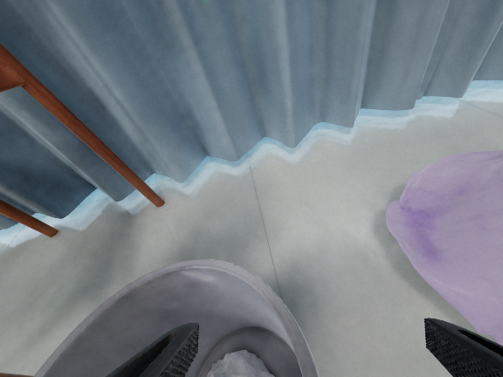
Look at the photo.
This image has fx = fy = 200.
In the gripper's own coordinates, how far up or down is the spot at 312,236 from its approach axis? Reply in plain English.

You'd move 28 millimetres down.

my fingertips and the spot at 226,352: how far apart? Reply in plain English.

Approximately 357 millimetres.

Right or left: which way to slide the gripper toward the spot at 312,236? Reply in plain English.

It's right for the spot at 312,236.

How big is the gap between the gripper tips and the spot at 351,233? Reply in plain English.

roughly 407 millimetres

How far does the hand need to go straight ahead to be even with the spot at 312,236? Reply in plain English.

It's 386 millimetres.

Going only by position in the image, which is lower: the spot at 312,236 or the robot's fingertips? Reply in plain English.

The robot's fingertips are lower in the image.

